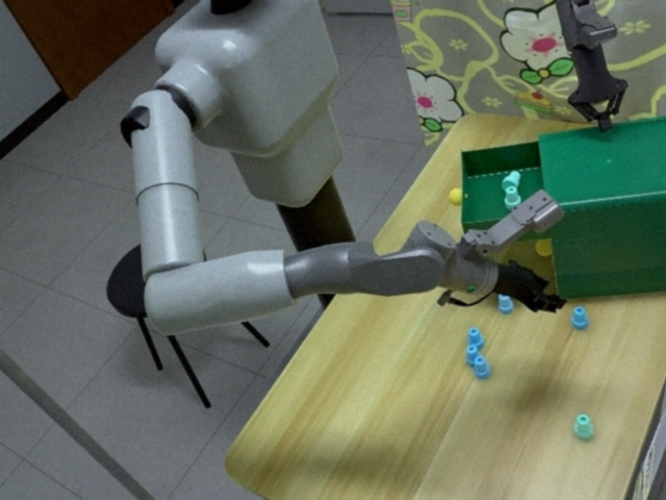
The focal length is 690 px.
Along the viewing direction, how far away is the point at [365, 488]? about 43.5 inches
The point at [553, 135] closer than the point at [306, 226]? yes
Need depth of the point at [227, 6] from the camera. about 43.0 inches
Which one is deeper in the image, the point at [453, 233] or the point at [611, 466]? the point at [453, 233]
I'd like the distance from the camera to the point at [544, 361]. about 46.1 inches
